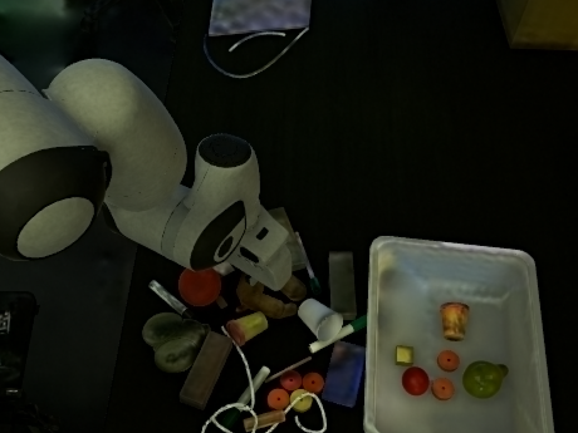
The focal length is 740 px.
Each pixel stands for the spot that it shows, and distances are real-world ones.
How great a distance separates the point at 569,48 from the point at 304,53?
1.989 feet

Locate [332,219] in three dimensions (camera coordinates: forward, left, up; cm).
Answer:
(142.0, -8.2, -0.5)

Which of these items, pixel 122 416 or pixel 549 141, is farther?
pixel 549 141

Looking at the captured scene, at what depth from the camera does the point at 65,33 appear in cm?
276.0

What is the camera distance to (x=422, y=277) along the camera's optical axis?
1336 millimetres

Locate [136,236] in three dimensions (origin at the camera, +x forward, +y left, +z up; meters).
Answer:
(0.962, 0.200, -0.026)

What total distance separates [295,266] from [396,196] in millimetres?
269

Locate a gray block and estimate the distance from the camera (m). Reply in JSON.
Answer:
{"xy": [339, 269], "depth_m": 1.326}

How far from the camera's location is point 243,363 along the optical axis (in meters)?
1.233

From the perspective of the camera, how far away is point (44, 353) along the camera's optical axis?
6.561ft

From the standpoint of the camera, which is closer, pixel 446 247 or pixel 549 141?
pixel 446 247

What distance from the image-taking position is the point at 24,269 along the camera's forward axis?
2.152 m

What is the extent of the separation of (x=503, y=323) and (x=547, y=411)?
215mm

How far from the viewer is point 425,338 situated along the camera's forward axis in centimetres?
127.8

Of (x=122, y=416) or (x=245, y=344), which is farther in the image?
(x=245, y=344)

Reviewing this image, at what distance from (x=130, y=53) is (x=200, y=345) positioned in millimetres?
1752

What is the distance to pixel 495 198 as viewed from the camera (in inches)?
57.92

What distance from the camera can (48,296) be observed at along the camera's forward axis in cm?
210.3
